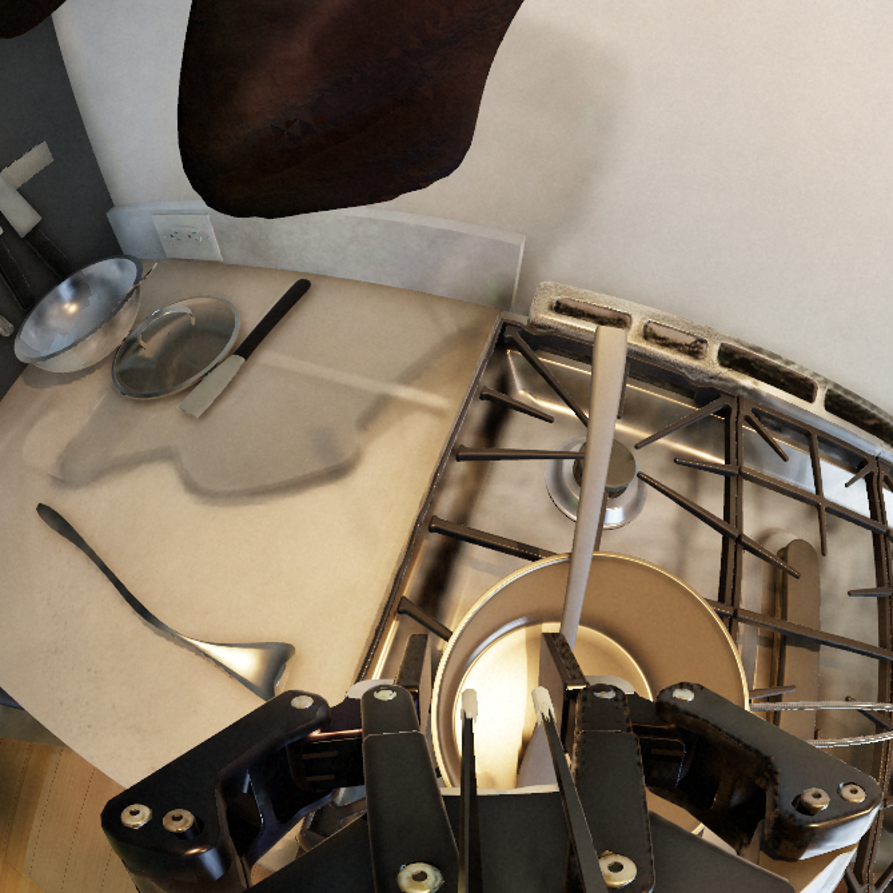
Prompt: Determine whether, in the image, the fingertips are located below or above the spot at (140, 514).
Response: Below

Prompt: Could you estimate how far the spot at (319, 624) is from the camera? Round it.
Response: 0.38 metres

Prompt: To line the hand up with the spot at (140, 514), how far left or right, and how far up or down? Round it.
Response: Left: 0.33 metres / up: 0.01 metres

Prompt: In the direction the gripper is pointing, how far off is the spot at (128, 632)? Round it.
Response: 0.20 metres

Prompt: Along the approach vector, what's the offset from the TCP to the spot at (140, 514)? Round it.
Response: 0.27 metres

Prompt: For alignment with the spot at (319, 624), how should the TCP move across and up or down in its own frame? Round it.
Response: Left: 0.13 metres / down: 0.08 metres

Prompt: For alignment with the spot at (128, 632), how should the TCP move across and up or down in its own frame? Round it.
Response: Left: 0.31 metres / down: 0.09 metres

